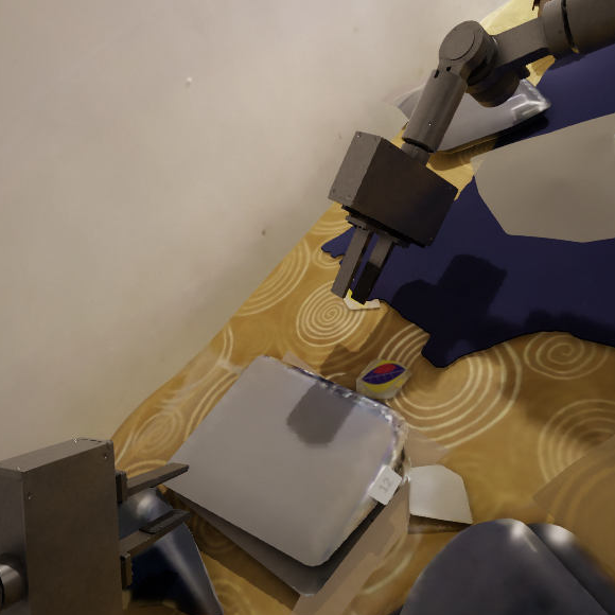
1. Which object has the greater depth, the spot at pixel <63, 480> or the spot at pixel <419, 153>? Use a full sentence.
Out of the spot at pixel <63, 480> and the spot at pixel <419, 153>, the one further from the camera is the spot at pixel <419, 153>.
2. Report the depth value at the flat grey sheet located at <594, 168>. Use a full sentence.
The flat grey sheet located at <594, 168> is at a depth of 66.9 centimeters.
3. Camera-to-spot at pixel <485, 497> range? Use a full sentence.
The spot at pixel <485, 497> lies at roughly 50.9 centimeters from the camera.
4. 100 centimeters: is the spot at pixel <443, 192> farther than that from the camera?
No
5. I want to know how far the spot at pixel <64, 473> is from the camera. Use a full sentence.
Looking through the camera, the spot at pixel <64, 473> is about 40.2 centimeters away.
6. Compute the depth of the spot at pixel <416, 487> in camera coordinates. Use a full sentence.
The spot at pixel <416, 487> is at a depth of 53.1 centimeters.
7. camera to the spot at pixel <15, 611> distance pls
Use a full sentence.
The estimated depth of the spot at pixel <15, 611> from the camera is 38.3 centimeters.
